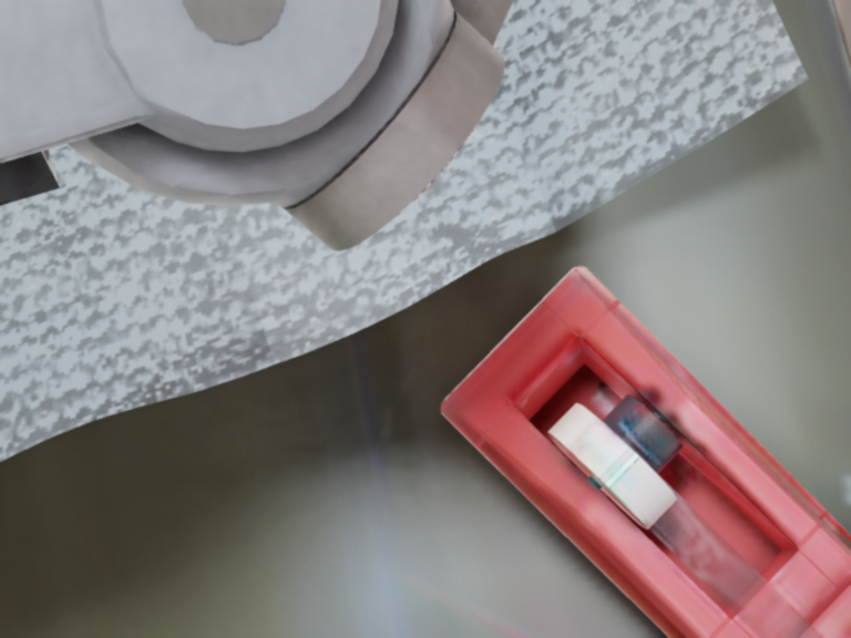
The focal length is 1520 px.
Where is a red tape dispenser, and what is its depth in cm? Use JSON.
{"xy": [581, 372], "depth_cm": 49.8}
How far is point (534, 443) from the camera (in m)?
0.451
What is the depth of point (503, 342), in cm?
45.4
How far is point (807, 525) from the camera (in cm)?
44.7
